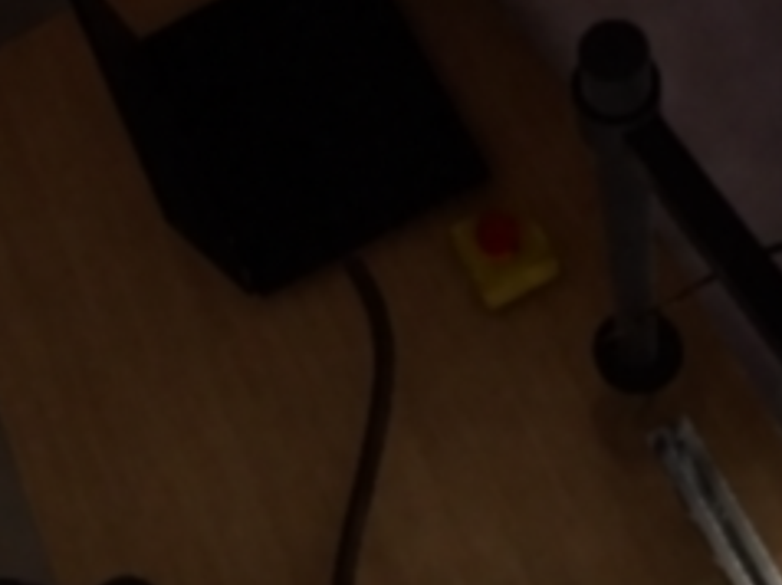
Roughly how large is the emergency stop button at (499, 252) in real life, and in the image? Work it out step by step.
Physical size ≈ 7.1 cm
Opposite edges: (467, 269), (542, 231)
Apparent size = sqrt((542 - 467)^2 + (269 - 231)^2) = 84 px
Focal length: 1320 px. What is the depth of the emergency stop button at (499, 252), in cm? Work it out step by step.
Depth = focal length * physical size / apparent size = 1320 * 7.1 / 84 = 111.6 cm
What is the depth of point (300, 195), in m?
1.22
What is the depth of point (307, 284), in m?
1.22
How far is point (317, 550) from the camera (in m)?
1.13
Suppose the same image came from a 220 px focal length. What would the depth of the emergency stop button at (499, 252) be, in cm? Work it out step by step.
Depth = focal length * physical size / apparent size = 220 * 7.1 / 84 = 18.6 cm
